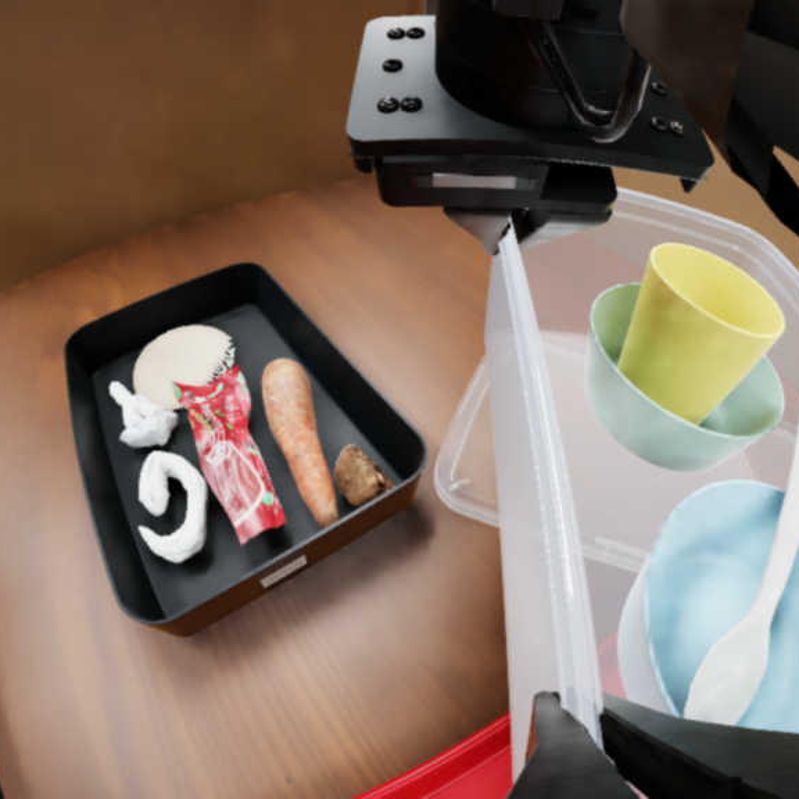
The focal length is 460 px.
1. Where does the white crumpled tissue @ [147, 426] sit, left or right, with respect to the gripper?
Left
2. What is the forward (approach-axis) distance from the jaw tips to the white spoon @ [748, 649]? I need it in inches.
~2.3 in
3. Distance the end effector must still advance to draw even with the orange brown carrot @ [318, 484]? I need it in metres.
~0.167 m
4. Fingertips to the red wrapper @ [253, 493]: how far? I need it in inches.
~8.2 in
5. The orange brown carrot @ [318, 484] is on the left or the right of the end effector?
Left
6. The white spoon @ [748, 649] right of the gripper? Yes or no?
Yes
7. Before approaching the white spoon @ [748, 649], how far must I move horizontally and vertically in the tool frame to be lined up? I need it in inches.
3.7 in to the right, then 1.2 in down
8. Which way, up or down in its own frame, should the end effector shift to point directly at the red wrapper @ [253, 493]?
Up
